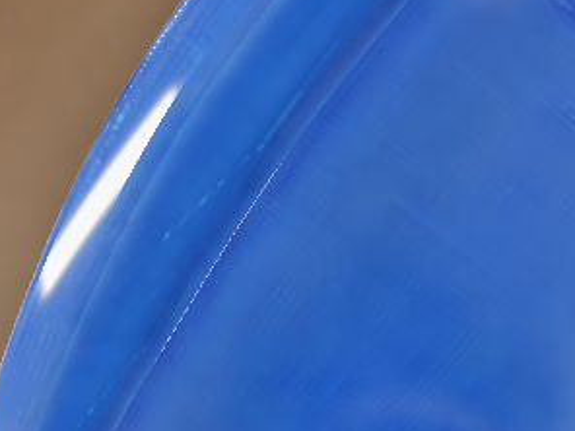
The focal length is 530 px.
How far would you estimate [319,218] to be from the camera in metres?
0.105

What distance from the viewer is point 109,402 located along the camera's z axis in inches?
4.79

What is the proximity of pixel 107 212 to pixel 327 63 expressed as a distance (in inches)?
1.89

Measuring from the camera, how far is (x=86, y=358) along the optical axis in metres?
0.105

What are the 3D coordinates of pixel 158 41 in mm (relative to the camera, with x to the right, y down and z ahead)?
(-22, -27, 82)

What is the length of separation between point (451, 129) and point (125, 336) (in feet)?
0.263

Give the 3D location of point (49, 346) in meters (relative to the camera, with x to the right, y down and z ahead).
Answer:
(-0.048, 0.025, 0.097)

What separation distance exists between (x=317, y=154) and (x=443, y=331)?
4.4 centimetres

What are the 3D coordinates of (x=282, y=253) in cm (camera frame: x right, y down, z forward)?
(-0.1, 0.8, 10.8)

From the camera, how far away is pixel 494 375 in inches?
4.05

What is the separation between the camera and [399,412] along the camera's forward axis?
0.109m

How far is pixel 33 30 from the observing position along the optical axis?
4.57 inches

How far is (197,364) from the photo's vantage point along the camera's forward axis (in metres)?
0.117

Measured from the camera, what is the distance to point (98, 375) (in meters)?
0.112

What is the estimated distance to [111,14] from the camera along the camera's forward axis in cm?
11.1
